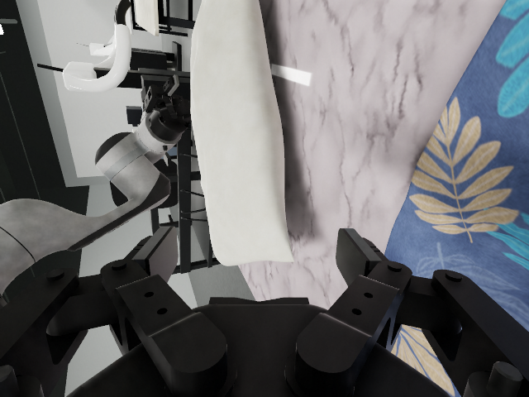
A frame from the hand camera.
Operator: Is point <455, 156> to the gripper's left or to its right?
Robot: right
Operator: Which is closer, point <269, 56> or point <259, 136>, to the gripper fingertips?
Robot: point <259, 136>
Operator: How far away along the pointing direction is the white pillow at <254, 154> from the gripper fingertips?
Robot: 184 mm
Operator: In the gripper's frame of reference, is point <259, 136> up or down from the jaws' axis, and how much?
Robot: 44 mm up
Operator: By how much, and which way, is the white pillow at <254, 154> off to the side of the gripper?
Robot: 2 mm left
